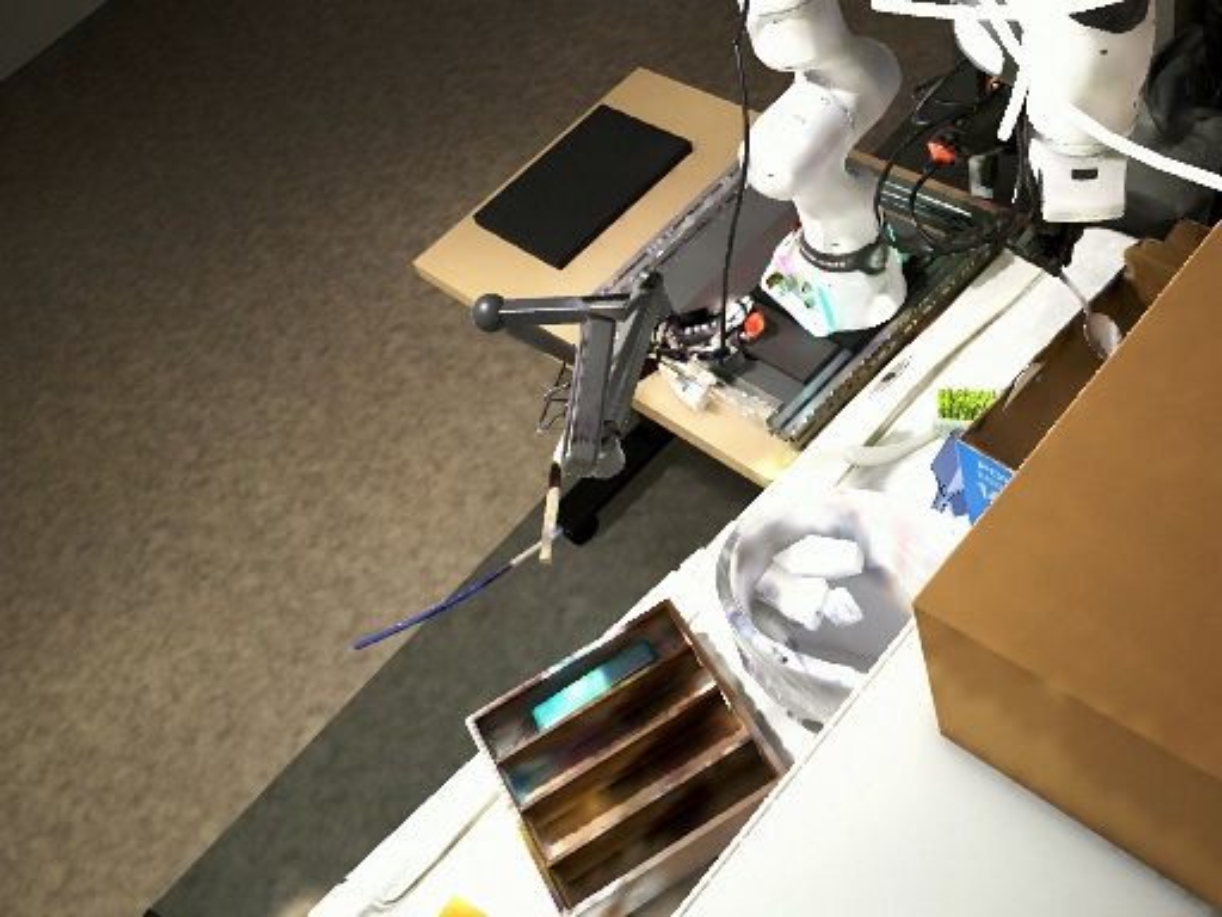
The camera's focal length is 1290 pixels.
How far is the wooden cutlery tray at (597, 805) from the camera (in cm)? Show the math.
True size: about 27.5 cm
Edge pixels: (520, 832), (739, 700)
Apparent size = sqrt((739 - 520)^2 + (832 - 700)^2) = 256 px
Depth = focal length * true size / apparent size = 1290 * 27.5 / 256 = 138.6 cm
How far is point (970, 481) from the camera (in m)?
1.358
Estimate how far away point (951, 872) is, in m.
0.626
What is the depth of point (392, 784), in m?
2.651
